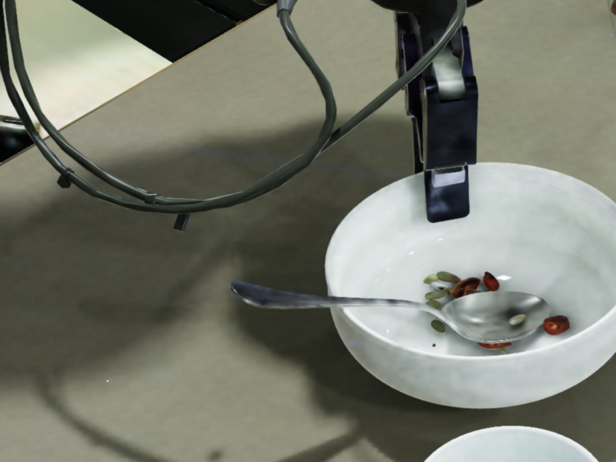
Tell me how far into the scene the metal spoon seen at <493, 309> sits, measured from the camera. -> Around 1.35 metres
distance from camera to the cranberry seen at <557, 323>? -> Around 1.33 metres
Depth reading at the dried fruit seen at <463, 290>? -> Around 1.36 metres
how far away is point <303, 211> from the camera in this shot -> Around 1.46 metres
